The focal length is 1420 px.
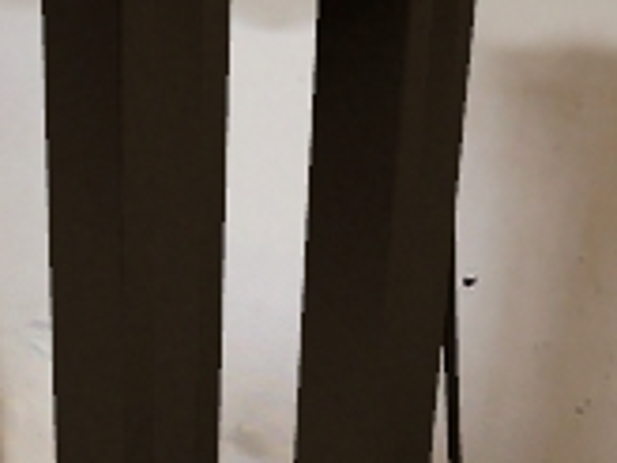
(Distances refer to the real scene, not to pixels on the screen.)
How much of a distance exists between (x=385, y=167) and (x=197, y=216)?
137mm

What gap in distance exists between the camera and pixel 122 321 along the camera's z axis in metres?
0.510

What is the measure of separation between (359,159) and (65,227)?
0.114 meters

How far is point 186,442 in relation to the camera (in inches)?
24.38

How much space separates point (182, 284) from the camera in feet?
1.927

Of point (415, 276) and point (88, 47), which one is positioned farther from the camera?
point (415, 276)

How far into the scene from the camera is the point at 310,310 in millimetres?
484

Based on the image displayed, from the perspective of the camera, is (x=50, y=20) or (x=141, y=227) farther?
(x=141, y=227)

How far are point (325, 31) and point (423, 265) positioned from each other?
0.448 ft

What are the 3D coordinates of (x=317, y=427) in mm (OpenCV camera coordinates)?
(3, 68, 502)

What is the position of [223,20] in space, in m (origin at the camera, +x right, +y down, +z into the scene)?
(-0.033, -0.083, 0.558)

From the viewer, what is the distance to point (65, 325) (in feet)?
1.701

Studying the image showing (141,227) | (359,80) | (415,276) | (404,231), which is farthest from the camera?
(415,276)

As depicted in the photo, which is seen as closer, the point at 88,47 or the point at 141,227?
the point at 88,47

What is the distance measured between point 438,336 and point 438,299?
2.2 cm

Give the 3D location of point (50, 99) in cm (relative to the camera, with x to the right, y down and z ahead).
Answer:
(-8.8, -4.5, 48.2)

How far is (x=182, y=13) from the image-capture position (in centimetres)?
53.8

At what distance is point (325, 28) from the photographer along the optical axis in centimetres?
44.2

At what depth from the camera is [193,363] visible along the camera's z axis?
601 mm

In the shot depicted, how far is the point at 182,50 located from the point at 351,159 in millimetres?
117

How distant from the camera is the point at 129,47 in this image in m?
0.472

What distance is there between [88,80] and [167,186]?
103 mm

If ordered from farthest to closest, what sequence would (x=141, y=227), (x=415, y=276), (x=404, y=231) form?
(x=415, y=276), (x=141, y=227), (x=404, y=231)
